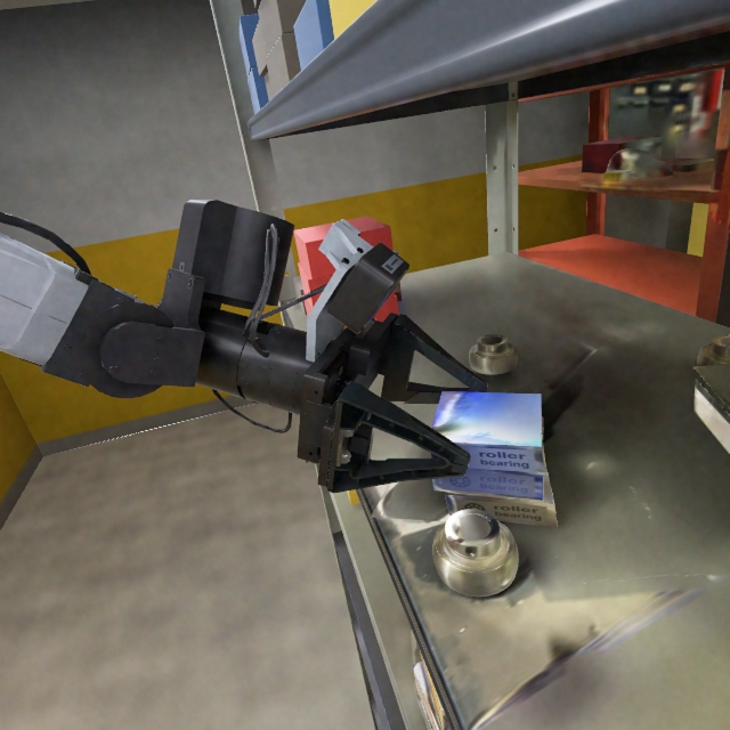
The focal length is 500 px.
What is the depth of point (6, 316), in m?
0.25
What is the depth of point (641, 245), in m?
1.79
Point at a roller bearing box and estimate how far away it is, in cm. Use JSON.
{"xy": [470, 416], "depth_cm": 32.1}
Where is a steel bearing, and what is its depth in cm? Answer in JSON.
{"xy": [479, 544], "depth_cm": 26.3}
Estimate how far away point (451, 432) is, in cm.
30.7
